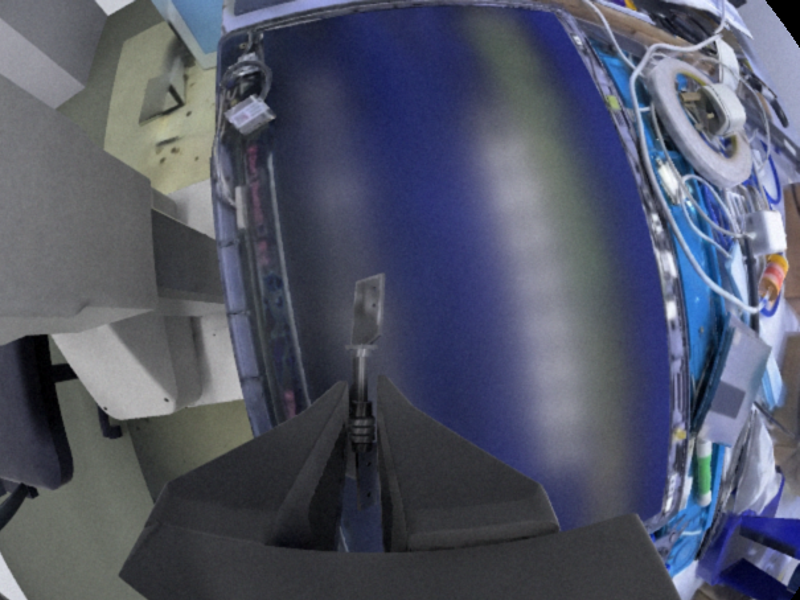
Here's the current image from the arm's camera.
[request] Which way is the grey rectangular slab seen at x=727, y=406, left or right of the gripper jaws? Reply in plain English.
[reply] Relative to the end effector, the grey rectangular slab seen at x=727, y=406 falls on the right.
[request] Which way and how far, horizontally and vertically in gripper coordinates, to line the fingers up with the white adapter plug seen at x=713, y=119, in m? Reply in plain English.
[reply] To center the white adapter plug seen at x=713, y=119 on the tool axis, the gripper moves 0.265 meters to the right and 0.151 meters up.
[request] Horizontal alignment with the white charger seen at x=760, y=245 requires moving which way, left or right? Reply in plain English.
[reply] Measured against the claw, the white charger seen at x=760, y=245 lies right.
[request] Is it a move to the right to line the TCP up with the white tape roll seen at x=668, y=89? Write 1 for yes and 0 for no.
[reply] 1
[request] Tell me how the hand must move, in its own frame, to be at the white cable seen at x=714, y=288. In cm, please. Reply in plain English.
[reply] The hand-frame displacement from the fingertips to the white cable seen at x=714, y=288 is 22.0 centimeters to the right, 2.7 centimeters up and 4.7 centimeters forward.
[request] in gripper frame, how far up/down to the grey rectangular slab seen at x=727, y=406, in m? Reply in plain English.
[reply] For the arm to point straight at the grey rectangular slab seen at x=727, y=406, its up/down shift in the gripper's frame is 0.049 meters down.
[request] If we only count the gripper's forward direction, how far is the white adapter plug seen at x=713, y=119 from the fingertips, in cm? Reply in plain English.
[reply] The forward distance from the fingertips along the tool axis to the white adapter plug seen at x=713, y=119 is 10.1 centimeters.
